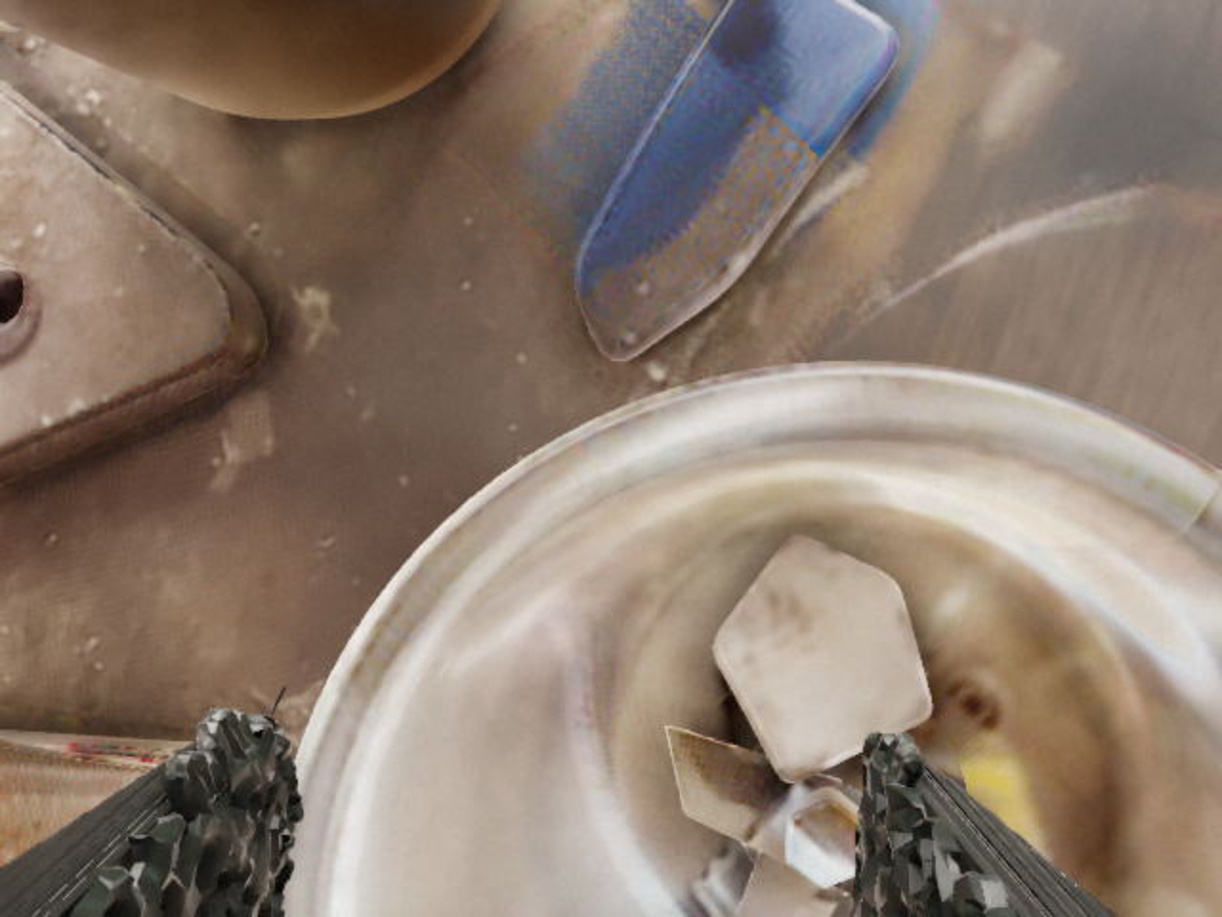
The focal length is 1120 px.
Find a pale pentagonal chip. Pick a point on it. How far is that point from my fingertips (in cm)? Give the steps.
Where the fingertips would meet: at (571, 786), depth ≈ 9.7 cm
Pale pentagonal chip: at (808, 688), depth ≈ 17.5 cm
Forward = object depth - fingertip depth = 17.5 - 9.7 = 7.8 cm
Right of the fingertips ≈ 3.4 cm
Down from the fingertips ≈ 0.8 cm
Total distance = √(forward² + right² + down²) = √(7.8² + 3.4² + 0.8²) = 8.5 cm
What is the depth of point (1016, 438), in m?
0.123
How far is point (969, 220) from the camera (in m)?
0.224
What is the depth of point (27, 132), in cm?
23.5
